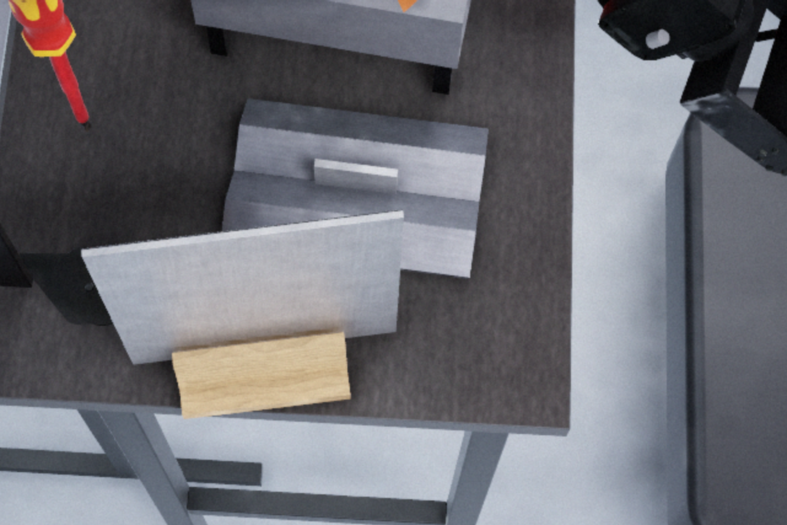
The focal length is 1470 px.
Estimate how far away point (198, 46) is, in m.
1.050
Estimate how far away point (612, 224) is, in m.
1.925
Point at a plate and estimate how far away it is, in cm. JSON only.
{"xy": [295, 295], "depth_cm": 88.2}
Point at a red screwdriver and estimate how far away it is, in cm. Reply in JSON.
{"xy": [50, 16], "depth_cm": 71.1}
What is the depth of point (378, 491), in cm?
181.9
